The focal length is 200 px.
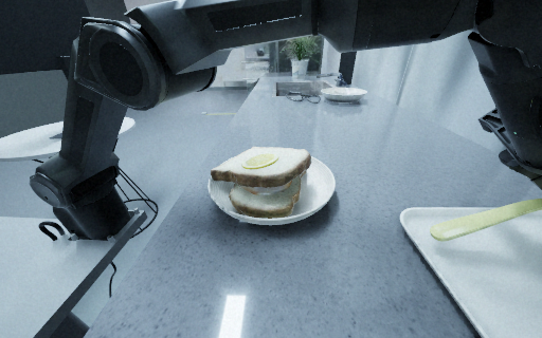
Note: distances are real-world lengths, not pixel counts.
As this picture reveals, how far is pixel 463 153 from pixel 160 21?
1.905 ft

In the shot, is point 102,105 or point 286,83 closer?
point 102,105

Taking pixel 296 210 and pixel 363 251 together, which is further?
pixel 296 210

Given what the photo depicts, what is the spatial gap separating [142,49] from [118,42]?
1.8cm

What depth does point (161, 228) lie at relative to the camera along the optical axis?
0.27 meters

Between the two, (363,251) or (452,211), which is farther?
(452,211)

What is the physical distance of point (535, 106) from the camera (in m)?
0.12

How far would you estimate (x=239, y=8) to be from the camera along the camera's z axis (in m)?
0.13

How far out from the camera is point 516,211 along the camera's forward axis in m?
0.19

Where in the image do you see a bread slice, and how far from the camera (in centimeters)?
(231, 171), 28.7 centimeters

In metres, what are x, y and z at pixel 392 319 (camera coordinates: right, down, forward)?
(0.105, 0.131, 0.170)

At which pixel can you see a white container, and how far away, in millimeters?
(296, 70), 1596 millimeters

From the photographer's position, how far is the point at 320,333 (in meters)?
0.16

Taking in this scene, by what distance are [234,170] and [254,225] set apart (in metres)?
0.08

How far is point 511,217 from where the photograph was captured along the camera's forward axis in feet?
0.62

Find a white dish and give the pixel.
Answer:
[346, 98]

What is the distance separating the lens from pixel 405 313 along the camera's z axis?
0.572 feet

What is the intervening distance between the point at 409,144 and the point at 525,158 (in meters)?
0.34

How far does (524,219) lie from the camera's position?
25.9 cm

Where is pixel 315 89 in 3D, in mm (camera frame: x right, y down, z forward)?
(346, -615, 1515)

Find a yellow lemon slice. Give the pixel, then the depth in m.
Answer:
(248, 163), 0.297 m
